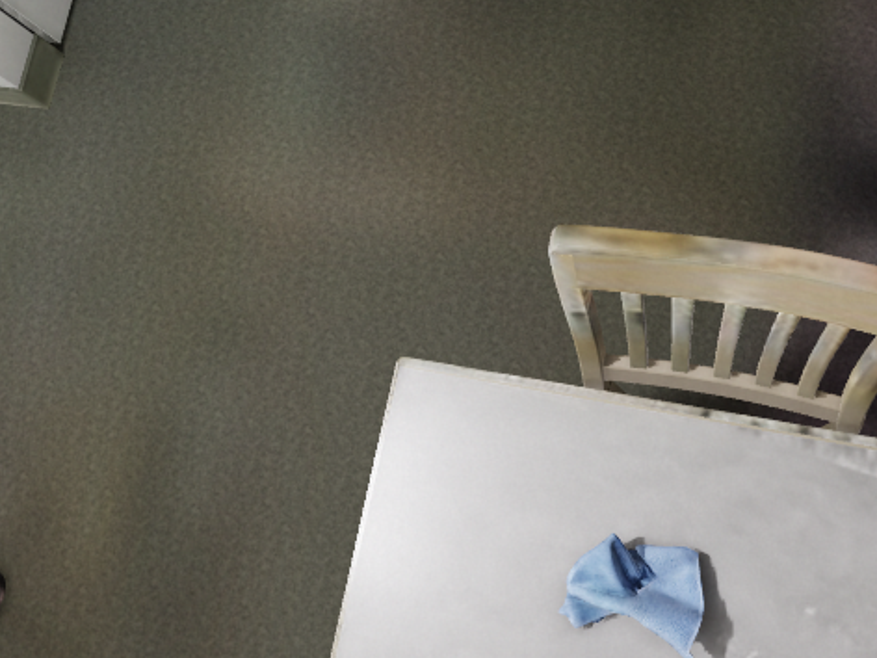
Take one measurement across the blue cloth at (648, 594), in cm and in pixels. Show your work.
True size ~ 15.5 cm
Edge pixels: (568, 575), (704, 608)
Size in pixels = sqrt((704 - 568)**2 + (608 - 575)**2) = 140 px
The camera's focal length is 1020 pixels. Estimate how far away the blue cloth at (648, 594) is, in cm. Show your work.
Depth = focal length * true size / size in pixels = 1020 * 15.5 / 140 = 112.9 cm
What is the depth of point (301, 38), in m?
2.271
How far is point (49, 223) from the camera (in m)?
2.268
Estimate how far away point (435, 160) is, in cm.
216.1
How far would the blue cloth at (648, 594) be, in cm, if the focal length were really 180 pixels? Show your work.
Depth = focal length * true size / size in pixels = 180 * 15.5 / 140 = 19.9 cm
